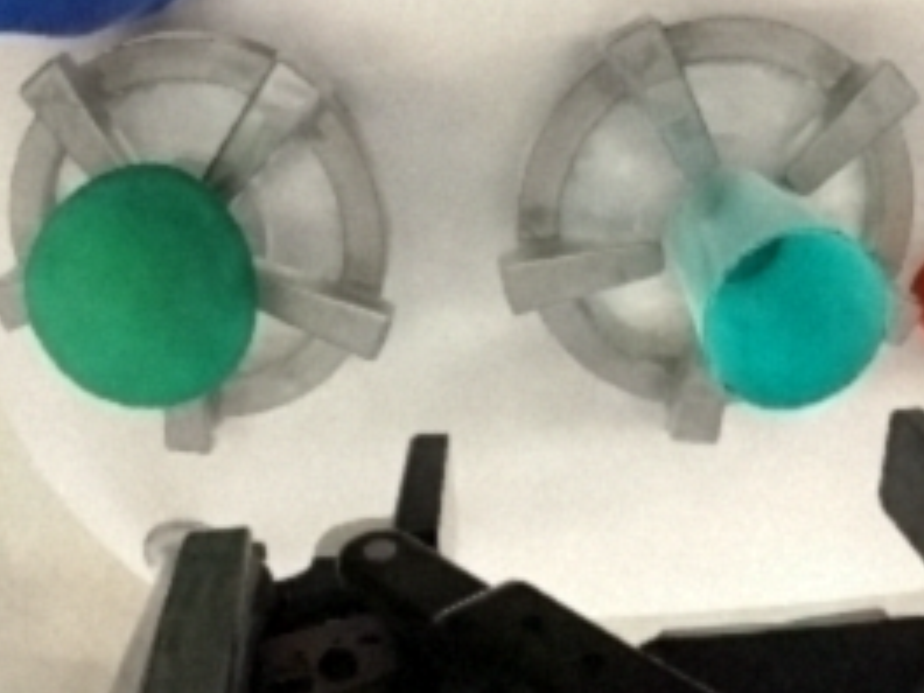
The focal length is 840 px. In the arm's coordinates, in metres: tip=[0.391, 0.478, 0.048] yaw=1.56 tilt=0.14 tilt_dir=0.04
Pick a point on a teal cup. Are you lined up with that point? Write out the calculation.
Teal cup: pixel (782, 299)
Going straight down, the gripper lands at: (609, 274)
Gap right in the picture ~ 0.051 m
Gap up in the picture ~ -0.005 m
Picture right, in the arm's axes = (cos(yaw), sin(yaw)) = (cos(1.56), sin(1.56)) = (0.011, 1.000)
Picture up, in the arm's axes = (-sin(yaw), cos(yaw)) = (-1.000, 0.011)
Move = gap right * picture right + gap up * picture up = 0.051 * (0.011, 1.000) + (-0.005) * (-1.000, 0.011) = (0.006, 0.051) m
Target = tip + move = (0.391, 0.478) + (0.006, 0.051) = (0.397, 0.529) m
Distance to move = sqrt(0.006**2 + 0.051**2) = 0.051 m
Lined up (within 0.02 m)? 0.051 >= 0.02, so no
